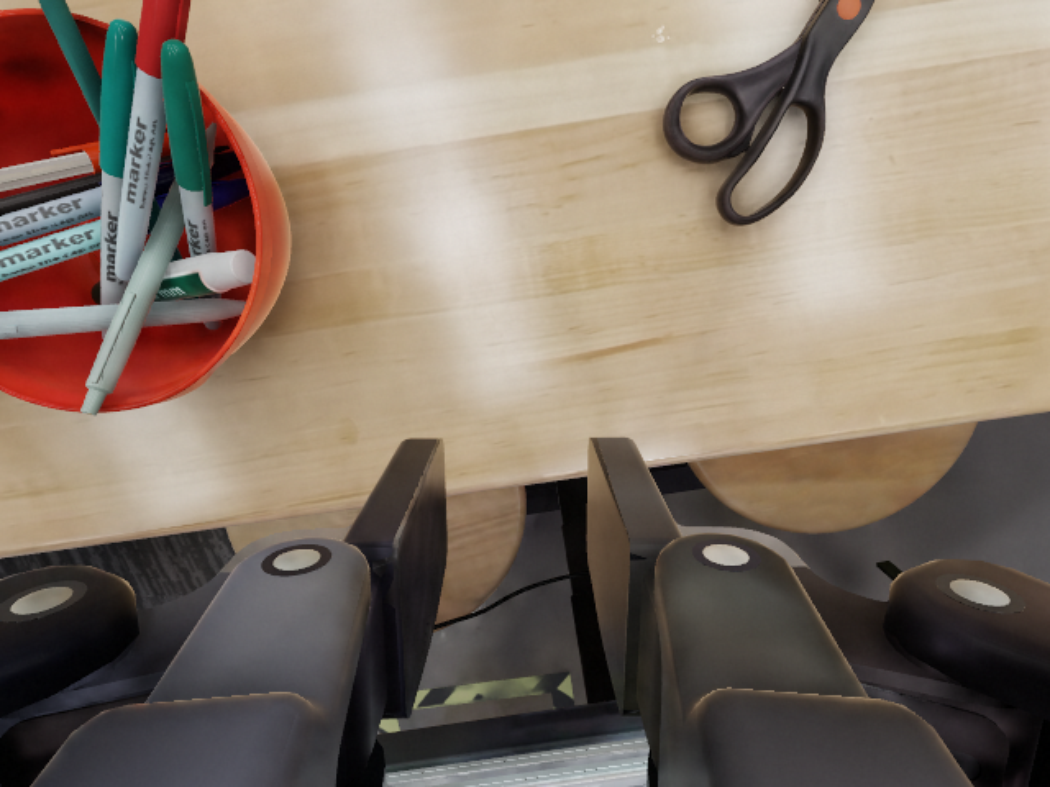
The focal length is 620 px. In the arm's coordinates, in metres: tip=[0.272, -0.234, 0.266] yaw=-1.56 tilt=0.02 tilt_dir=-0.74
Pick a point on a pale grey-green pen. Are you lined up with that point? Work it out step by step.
Pale grey-green pen: at (156, 254)
Where the gripper would land: (517, 333)
Error right in the picture ≈ -0.144 m
Error up in the picture ≈ 0.040 m
Picture right, in the arm's axes = (cos(yaw), sin(yaw)) = (cos(-1.56), sin(-1.56)) = (0.011, -1.000)
Picture up, in the arm's axes = (-sin(yaw), cos(yaw)) = (1.000, 0.011)
Move = error right × picture right + error up × picture up = -0.144 × (0.011, -1.000) + 0.040 × (1.000, 0.011) = (0.038, 0.144) m
Goal = tip + move = (0.272, -0.234) + (0.038, 0.144) = (0.310, -0.090) m
Distance to move = √(0.038² + 0.144²) = 0.149 m
Lined up (within 0.02 m)? 0.149 ≥ 0.02, so no
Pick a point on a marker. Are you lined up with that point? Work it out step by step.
Marker: at (112, 192)
Where the gripper would land: (517, 333)
Error right in the picture ≈ -0.152 m
Error up in the picture ≈ 0.063 m
Picture right, in the arm's axes = (cos(yaw), sin(yaw)) = (cos(-1.56), sin(-1.56)) = (0.011, -1.000)
Picture up, in the arm's axes = (-sin(yaw), cos(yaw)) = (1.000, 0.011)
Move = error right × picture right + error up × picture up = -0.152 × (0.011, -1.000) + 0.063 × (1.000, 0.011) = (0.061, 0.153) m
Goal = tip + move = (0.272, -0.234) + (0.061, 0.153) = (0.333, -0.081) m
Distance to move = √(0.061² + 0.153²) = 0.165 m
Lined up (within 0.02 m)? 0.165 ≥ 0.02, so no
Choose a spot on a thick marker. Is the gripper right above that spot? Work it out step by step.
Thick marker: at (181, 282)
Where the gripper would land: (517, 333)
Error right in the picture ≈ -0.135 m
Error up in the picture ≈ 0.028 m
Picture right, in the arm's axes = (cos(yaw), sin(yaw)) = (cos(-1.56), sin(-1.56)) = (0.011, -1.000)
Picture up, in the arm's axes = (-sin(yaw), cos(yaw)) = (1.000, 0.011)
Move = error right × picture right + error up × picture up = -0.135 × (0.011, -1.000) + 0.028 × (1.000, 0.011) = (0.027, 0.135) m
Goal = tip + move = (0.272, -0.234) + (0.027, 0.135) = (0.299, -0.099) m
Distance to move = √(0.027² + 0.135²) = 0.138 m
Lined up (within 0.02 m)? 0.138 ≥ 0.02, so no
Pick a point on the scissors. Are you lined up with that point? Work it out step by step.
Scissors: at (830, 25)
Where the gripper would land: (517, 333)
Error right in the picture ≈ 0.137 m
Error up in the picture ≈ 0.137 m
Picture right, in the arm's axes = (cos(yaw), sin(yaw)) = (cos(-1.56), sin(-1.56)) = (0.011, -1.000)
Picture up, in the arm's axes = (-sin(yaw), cos(yaw)) = (1.000, 0.011)
Move = error right × picture right + error up × picture up = 0.137 × (0.011, -1.000) + 0.137 × (1.000, 0.011) = (0.139, -0.135) m
Goal = tip + move = (0.272, -0.234) + (0.139, -0.135) = (0.411, -0.369) m
Distance to move = √(0.139² + (-0.135)²) = 0.194 m
Lined up (within 0.02 m)? 0.194 ≥ 0.02, so no
